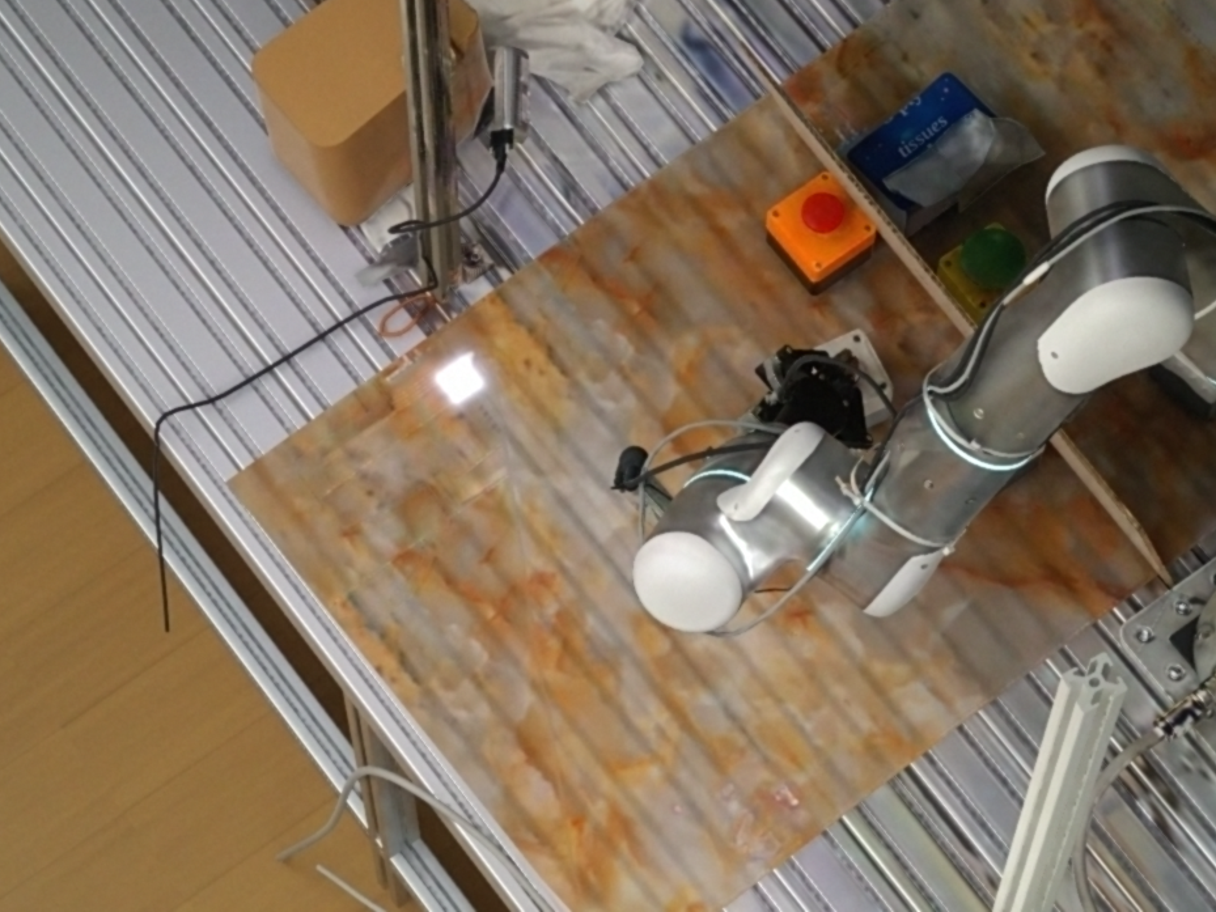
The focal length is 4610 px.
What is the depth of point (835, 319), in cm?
433.5
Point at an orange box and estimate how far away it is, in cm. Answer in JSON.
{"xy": [823, 212], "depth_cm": 428.0}
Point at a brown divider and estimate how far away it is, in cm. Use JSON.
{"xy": [936, 289], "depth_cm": 410.6}
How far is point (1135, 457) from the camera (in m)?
4.28
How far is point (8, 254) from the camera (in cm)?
518.6
